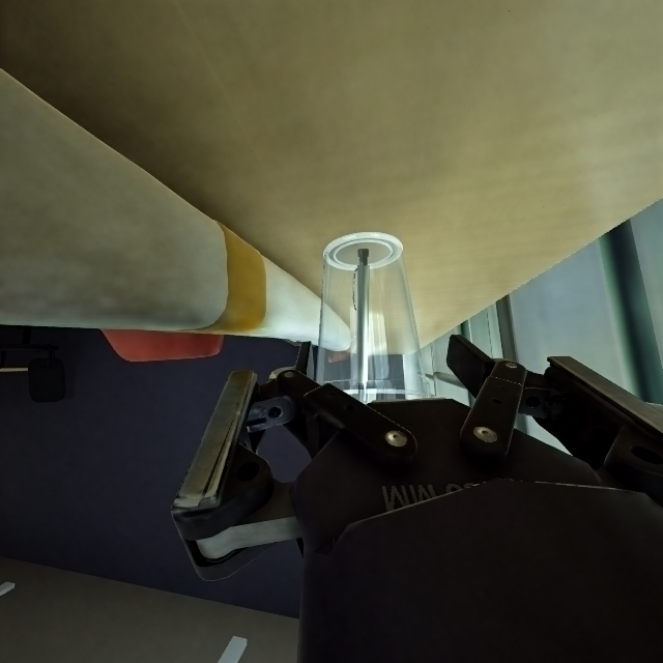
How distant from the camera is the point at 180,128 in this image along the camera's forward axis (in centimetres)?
9.8

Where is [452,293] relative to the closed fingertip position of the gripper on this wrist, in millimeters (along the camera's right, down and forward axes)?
(134, -60, 173)

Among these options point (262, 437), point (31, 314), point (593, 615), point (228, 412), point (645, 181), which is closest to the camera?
point (593, 615)

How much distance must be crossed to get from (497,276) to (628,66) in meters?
0.217

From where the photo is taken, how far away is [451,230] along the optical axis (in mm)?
179

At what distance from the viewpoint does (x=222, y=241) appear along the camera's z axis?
0.122 meters

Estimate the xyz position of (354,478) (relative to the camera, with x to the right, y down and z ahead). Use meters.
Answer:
(0.006, 0.039, 0.067)

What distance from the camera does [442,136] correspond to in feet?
0.343

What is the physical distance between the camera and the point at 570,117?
3.87 inches

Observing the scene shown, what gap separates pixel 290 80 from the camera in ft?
0.270

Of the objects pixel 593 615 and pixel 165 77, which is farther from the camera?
pixel 165 77

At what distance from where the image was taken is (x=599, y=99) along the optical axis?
92 millimetres

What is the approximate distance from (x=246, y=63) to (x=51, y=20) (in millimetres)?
49

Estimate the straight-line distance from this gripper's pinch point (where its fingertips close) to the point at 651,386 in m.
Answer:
0.539

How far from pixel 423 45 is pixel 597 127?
8.7cm

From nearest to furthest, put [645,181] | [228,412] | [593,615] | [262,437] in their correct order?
1. [593,615]
2. [228,412]
3. [262,437]
4. [645,181]

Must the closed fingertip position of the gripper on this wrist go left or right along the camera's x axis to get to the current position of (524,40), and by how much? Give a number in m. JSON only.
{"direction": "right", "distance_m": 0.026}

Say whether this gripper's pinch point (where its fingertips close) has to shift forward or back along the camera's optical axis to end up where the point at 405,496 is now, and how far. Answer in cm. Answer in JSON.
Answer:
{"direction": "back", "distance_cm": 11.0}

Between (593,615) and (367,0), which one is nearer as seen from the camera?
(593,615)

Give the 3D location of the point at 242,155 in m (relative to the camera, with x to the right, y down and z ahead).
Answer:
(-0.039, -0.077, 0.111)

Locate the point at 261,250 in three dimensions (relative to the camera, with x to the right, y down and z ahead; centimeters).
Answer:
(-5.5, -6.4, 19.9)

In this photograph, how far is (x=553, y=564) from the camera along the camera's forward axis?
2.8 centimetres

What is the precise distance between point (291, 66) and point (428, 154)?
66 millimetres

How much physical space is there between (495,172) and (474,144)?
0.085 ft

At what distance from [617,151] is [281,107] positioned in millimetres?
152

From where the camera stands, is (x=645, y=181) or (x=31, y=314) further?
(x=645, y=181)

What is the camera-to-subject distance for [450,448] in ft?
0.246
